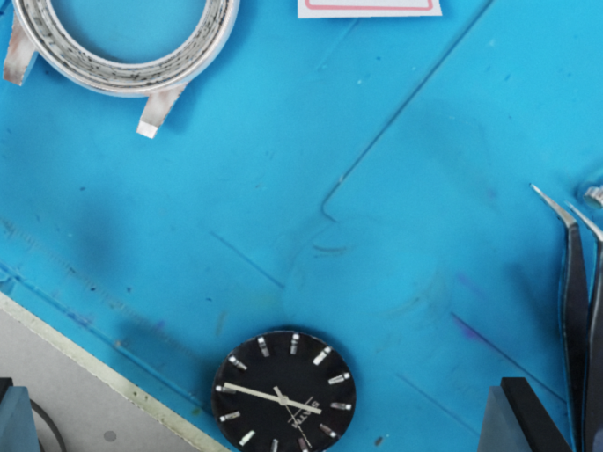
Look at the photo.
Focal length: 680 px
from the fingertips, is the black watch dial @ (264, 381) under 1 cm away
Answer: nope
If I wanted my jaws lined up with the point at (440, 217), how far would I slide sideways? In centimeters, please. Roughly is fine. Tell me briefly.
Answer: Probably 4 cm right.
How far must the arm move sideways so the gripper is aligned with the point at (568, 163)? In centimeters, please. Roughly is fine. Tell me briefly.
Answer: About 7 cm right.
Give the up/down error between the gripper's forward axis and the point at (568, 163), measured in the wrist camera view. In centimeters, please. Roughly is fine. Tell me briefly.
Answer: Moving 4 cm up aligns it.
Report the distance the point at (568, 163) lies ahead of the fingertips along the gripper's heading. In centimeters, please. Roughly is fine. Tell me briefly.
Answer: 4 cm more.
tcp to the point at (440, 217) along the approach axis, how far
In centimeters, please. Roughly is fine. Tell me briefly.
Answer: Roughly 4 cm ahead of the tips.
